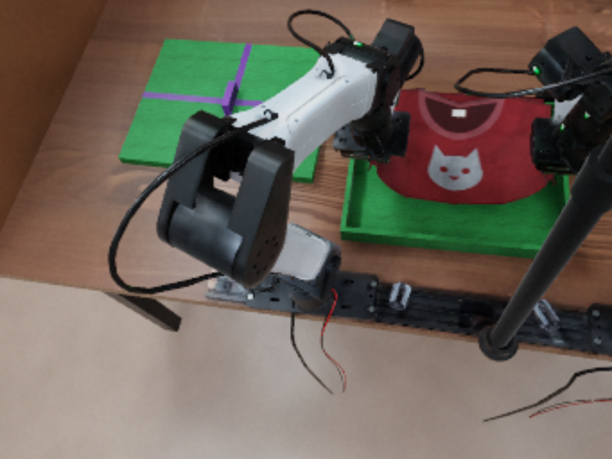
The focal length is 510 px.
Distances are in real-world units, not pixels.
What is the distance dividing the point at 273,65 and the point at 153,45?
28.2 cm

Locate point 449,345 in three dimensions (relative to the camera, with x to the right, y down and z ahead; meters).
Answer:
(0.418, 0.335, 1.498)

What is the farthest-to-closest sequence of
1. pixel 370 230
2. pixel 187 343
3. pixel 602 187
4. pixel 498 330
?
pixel 187 343 → pixel 370 230 → pixel 498 330 → pixel 602 187

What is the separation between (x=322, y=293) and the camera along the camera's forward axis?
693 mm

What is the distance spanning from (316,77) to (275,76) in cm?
51.8

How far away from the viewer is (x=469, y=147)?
86.4 centimetres

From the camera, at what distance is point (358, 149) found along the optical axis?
27.66 inches

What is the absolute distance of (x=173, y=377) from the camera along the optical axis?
155.9cm

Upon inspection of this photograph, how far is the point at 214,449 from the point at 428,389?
619mm

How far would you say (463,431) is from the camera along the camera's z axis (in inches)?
55.39

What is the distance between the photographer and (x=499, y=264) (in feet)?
2.61

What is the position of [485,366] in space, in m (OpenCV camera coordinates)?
(0.510, 0.388, 1.463)

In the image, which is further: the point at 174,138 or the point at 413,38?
the point at 174,138

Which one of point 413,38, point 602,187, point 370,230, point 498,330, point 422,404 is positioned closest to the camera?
point 602,187

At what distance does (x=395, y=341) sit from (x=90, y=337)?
3.100ft

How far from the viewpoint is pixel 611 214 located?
805 mm

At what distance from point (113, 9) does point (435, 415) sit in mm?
1309

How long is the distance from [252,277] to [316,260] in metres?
0.21

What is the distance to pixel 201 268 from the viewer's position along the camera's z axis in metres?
0.85

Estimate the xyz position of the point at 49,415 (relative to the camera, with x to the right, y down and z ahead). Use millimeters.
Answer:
(-755, 544, 1560)

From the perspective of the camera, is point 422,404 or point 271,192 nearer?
point 271,192

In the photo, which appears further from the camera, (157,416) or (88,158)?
(157,416)

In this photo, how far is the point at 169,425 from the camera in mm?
1507
